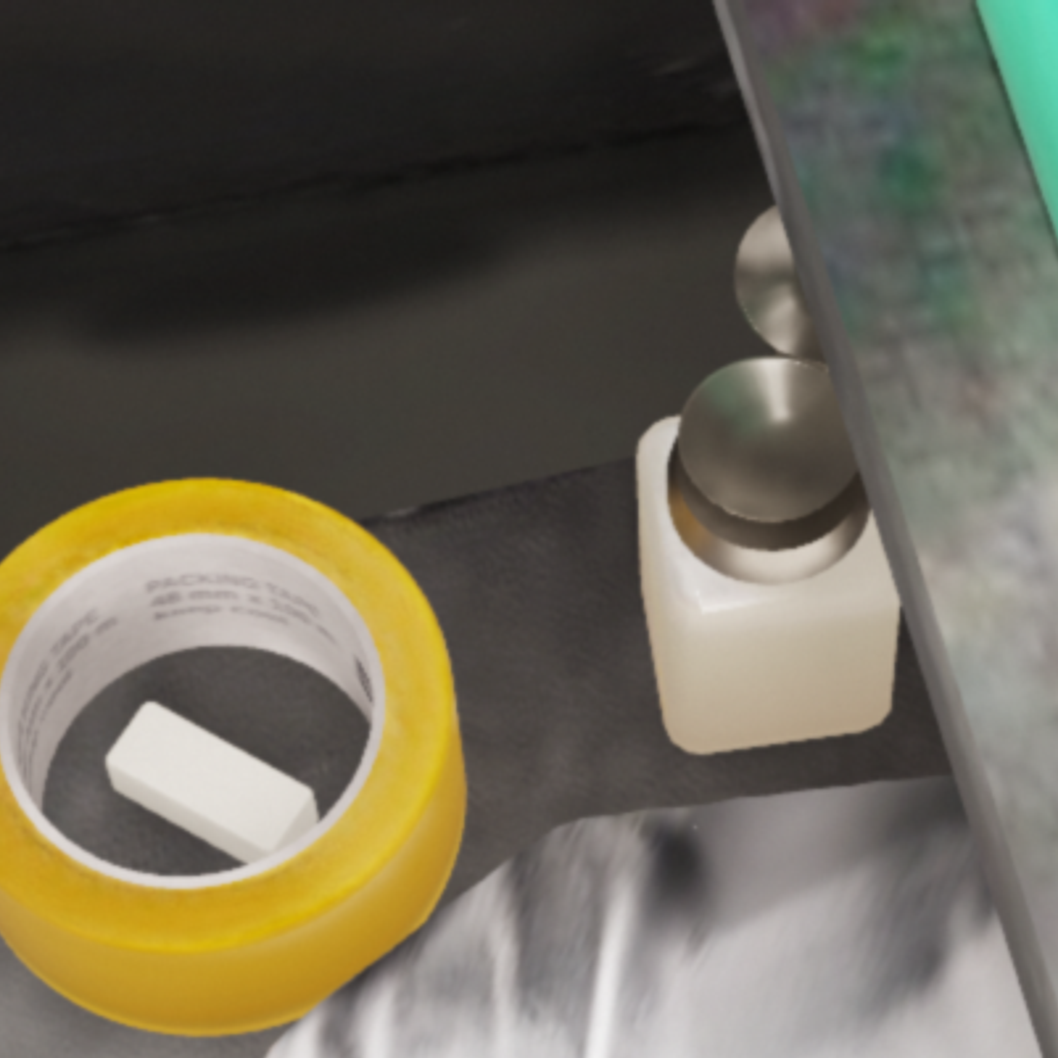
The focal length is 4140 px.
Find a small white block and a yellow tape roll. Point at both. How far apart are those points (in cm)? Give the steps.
Small white block: at (207, 769), depth: about 88.8 cm
Yellow tape roll: at (296, 953), depth: about 84.7 cm
Difference in the image plane: about 4.3 cm
Depth difference = 88.8 - 84.7 = 4.1 cm
Straight-line distance = sqrt(difference in the image plane^2 + depth difference^2) = sqrt(4.3^2 + 4.1^2) = 5.9 cm
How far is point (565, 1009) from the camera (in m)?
0.776
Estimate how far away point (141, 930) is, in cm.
83.6
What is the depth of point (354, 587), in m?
0.868
